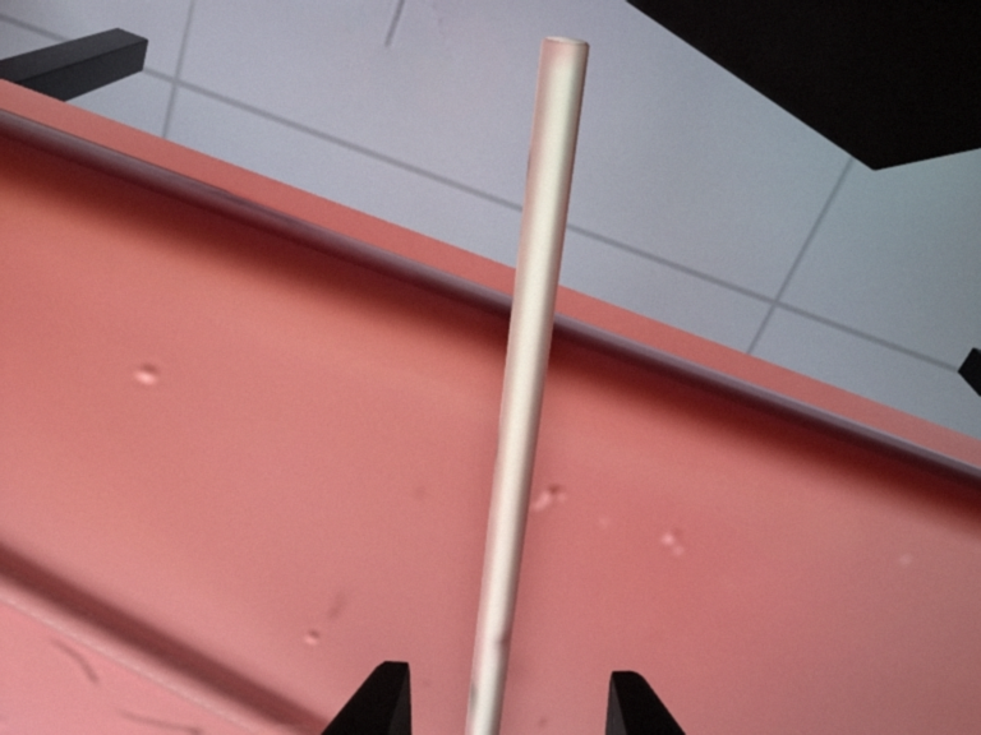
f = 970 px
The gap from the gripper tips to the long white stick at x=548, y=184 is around 62 mm.
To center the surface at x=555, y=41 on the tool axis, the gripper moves 4 mm to the right and 65 mm up.
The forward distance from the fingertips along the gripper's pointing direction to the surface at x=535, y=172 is 40 mm.
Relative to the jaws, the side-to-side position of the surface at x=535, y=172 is 2 mm to the right.
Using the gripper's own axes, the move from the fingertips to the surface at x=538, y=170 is 2 mm to the right, 49 mm up and 40 mm forward.
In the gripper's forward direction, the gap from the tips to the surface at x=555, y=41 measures 40 mm.
